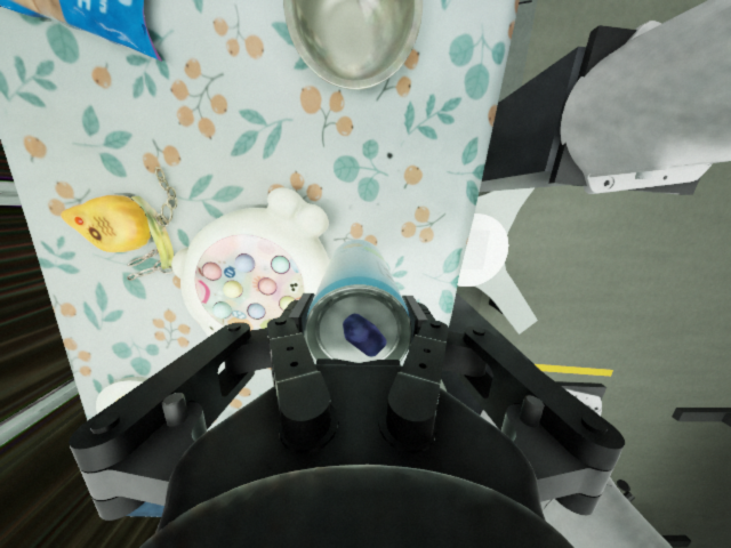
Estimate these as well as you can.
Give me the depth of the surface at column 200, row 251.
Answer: 29.7 centimeters.
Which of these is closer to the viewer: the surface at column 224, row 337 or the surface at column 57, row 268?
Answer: The surface at column 224, row 337.
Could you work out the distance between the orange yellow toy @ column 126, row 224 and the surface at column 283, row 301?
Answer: 21.8 centimeters.
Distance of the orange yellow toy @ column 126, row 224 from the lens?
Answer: 30.0 centimeters.
